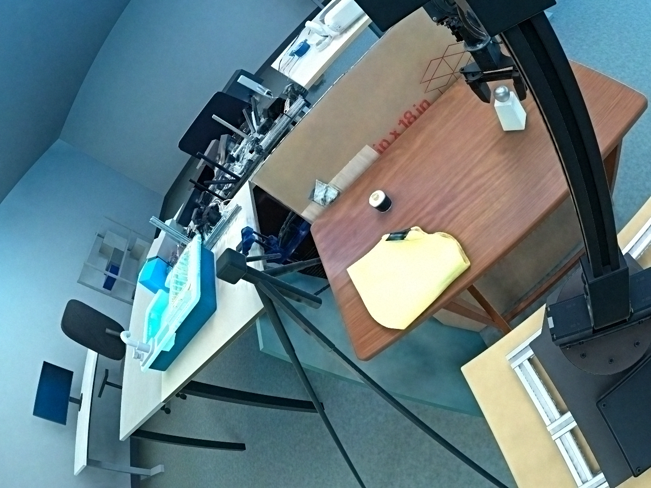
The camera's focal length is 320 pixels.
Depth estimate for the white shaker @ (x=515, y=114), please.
393 mm
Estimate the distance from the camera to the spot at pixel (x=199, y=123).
1607 mm
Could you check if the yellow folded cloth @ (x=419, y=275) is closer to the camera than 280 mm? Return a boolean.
false
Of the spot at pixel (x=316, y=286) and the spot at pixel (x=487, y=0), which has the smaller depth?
the spot at pixel (x=487, y=0)
